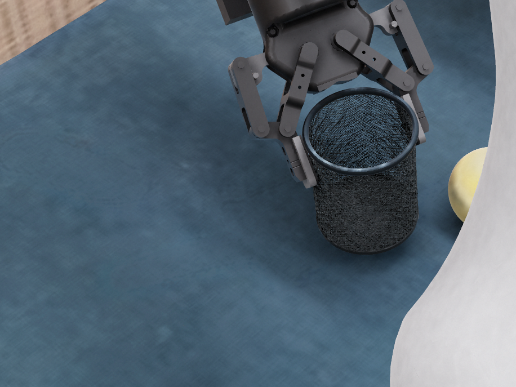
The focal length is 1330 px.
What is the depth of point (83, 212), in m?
1.065
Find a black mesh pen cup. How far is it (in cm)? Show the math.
Pixel: (359, 220)
Edges: (360, 87), (360, 254)
Size in pixels = 254 − 87 = 167 px
True size ≈ 12.5 cm
Depth = focal length × true size ÷ size in pixels = 1330 × 12.5 ÷ 167 = 99.6 cm
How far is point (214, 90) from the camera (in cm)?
116.3
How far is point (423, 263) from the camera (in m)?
1.014
